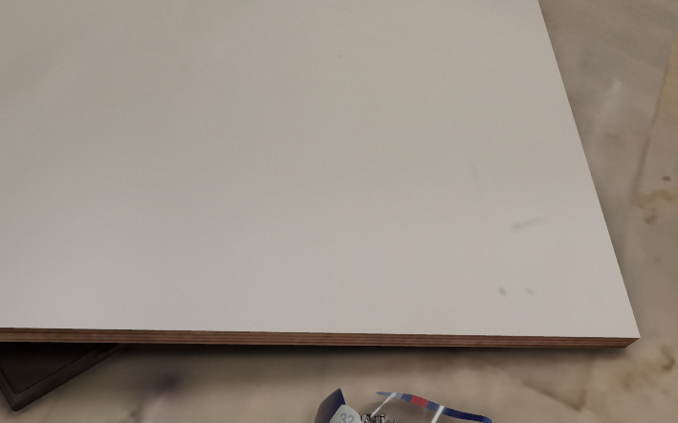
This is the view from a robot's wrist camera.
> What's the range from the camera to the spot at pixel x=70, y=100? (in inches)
I'd estimate 20.9 inches.
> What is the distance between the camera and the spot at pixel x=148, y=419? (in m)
That's 0.498 metres.
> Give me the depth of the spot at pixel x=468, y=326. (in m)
0.525 metres.
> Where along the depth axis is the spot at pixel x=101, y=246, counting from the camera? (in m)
0.484 metres.
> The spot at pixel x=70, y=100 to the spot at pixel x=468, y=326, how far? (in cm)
The distance is about 30.1 centimetres.
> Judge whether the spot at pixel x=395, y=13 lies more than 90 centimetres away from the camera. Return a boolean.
false
